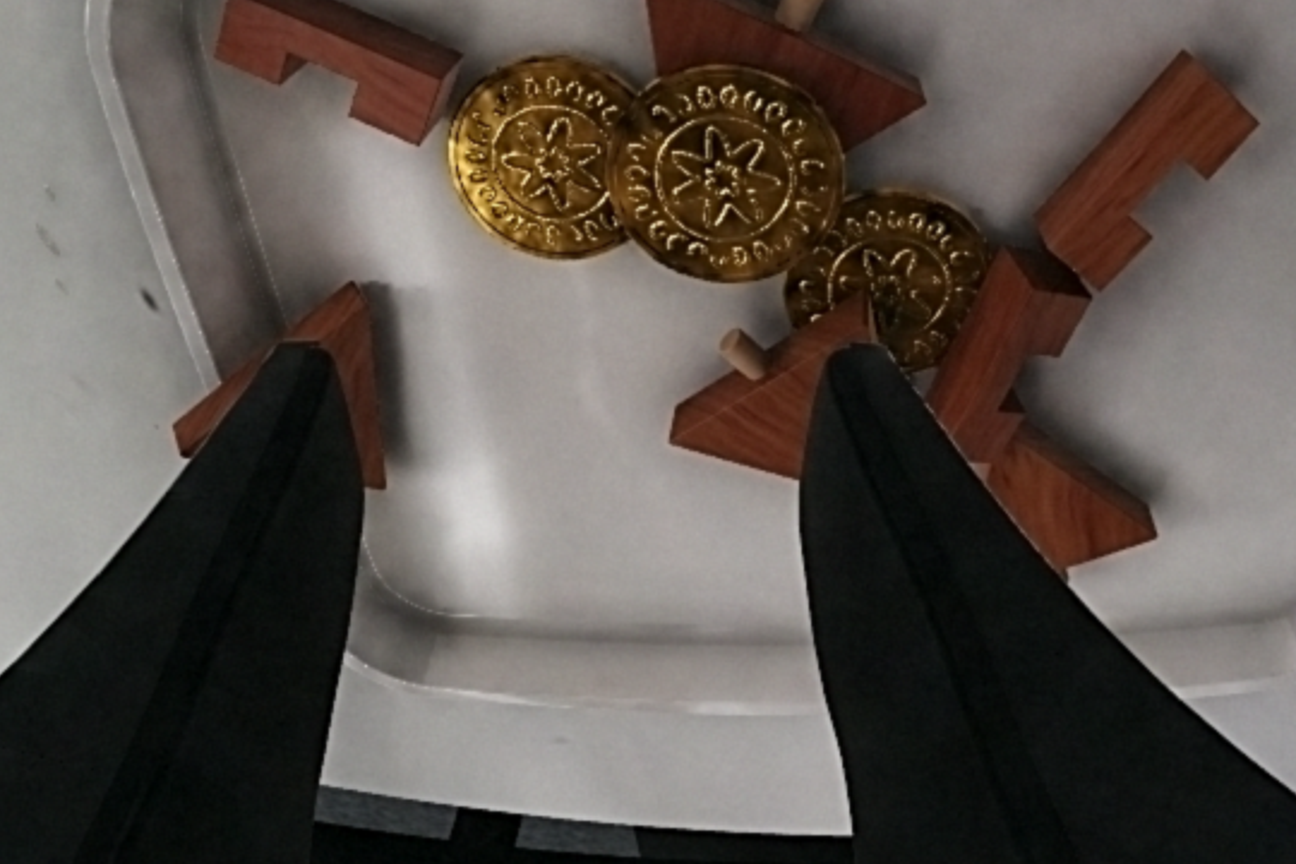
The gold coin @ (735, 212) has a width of 3.4cm.
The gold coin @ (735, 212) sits 15.2cm from the camera.
